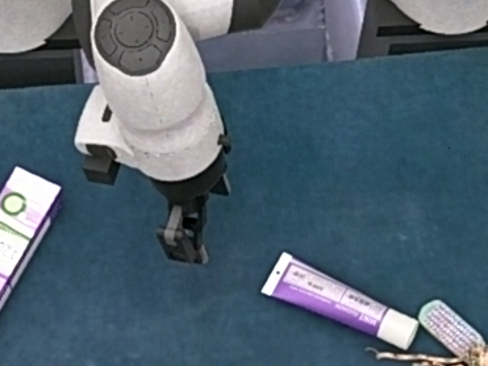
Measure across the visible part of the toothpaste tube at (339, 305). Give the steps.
Actual size ≈ 12.9 cm
Edges: (273, 272), (379, 325)
Apparent size = √((379 - 273)² + (325 - 272)²) = 119 px
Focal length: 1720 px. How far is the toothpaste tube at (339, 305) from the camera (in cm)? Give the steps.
Depth = focal length × actual size / apparent size = 1720 × 12.9 / 119 = 186.5 cm
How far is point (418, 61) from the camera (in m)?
1.950
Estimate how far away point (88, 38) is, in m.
1.473
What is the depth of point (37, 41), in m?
1.935
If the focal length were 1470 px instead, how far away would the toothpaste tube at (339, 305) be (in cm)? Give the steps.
Depth = focal length × actual size / apparent size = 1470 × 12.9 / 119 = 159.4 cm
